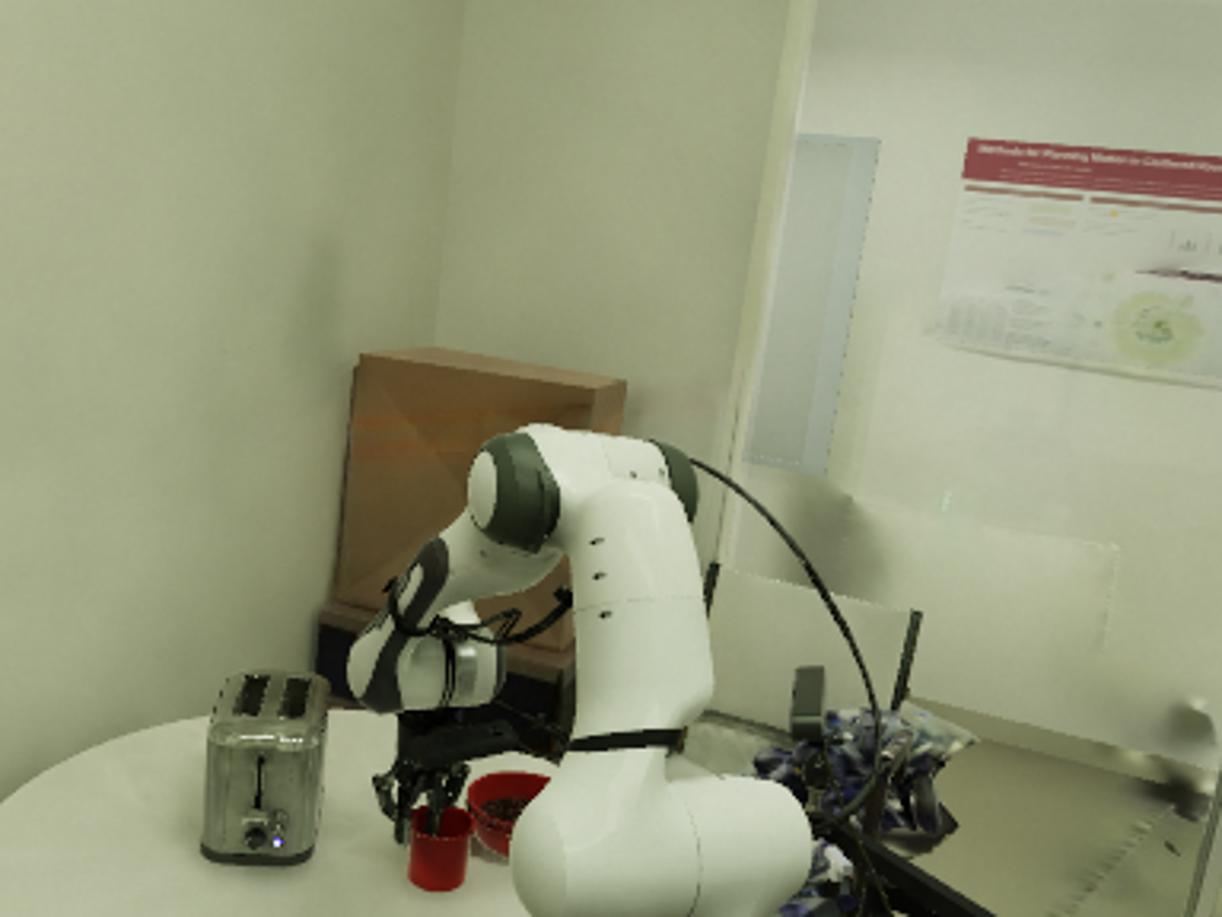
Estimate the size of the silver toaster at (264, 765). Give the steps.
Physical span ≈ 27.3 cm
Edges: (258, 865), (271, 669)
Apparent span = √((271 − 258)² + (865 − 669)²) = 196 px
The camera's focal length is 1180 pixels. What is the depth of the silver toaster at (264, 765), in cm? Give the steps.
Distance = focal length × physical span ÷ apparent span = 1180 × 27.3 ÷ 196 = 164.4 cm
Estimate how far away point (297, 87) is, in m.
2.112
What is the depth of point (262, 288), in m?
2.124
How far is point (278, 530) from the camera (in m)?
2.312
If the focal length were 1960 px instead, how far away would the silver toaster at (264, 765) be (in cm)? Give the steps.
Distance = focal length × physical span ÷ apparent span = 1960 × 27.3 ÷ 196 = 273.0 cm
